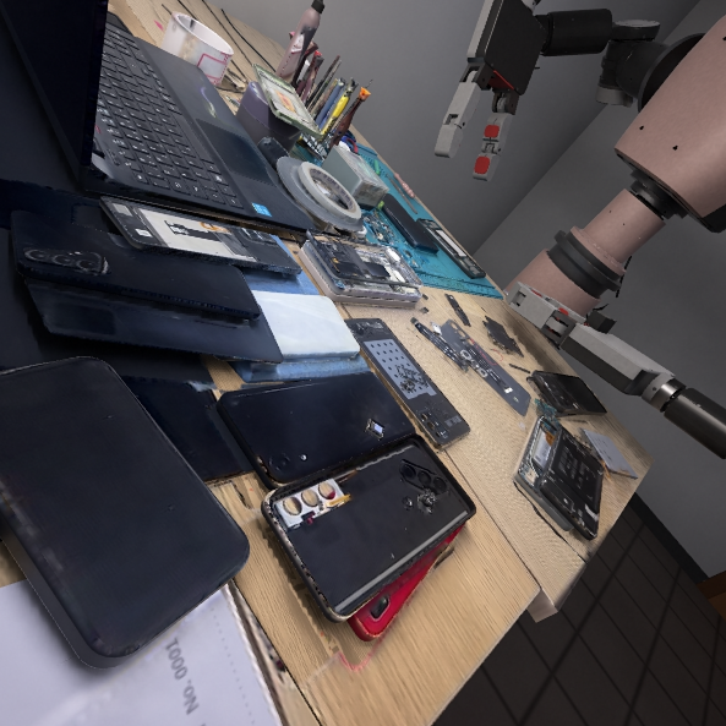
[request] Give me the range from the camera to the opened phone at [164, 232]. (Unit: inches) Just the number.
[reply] 14.9
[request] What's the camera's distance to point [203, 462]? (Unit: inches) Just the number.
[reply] 11.0
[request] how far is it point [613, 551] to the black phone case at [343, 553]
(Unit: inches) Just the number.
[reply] 87.6
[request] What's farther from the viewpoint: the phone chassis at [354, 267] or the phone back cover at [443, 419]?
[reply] phone chassis
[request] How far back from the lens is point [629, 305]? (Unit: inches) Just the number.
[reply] 96.0
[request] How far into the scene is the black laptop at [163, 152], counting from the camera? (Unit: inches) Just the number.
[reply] 18.1
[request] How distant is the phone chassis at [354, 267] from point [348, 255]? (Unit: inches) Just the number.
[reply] 0.9
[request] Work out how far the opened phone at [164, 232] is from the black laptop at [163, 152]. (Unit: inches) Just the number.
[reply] 5.2
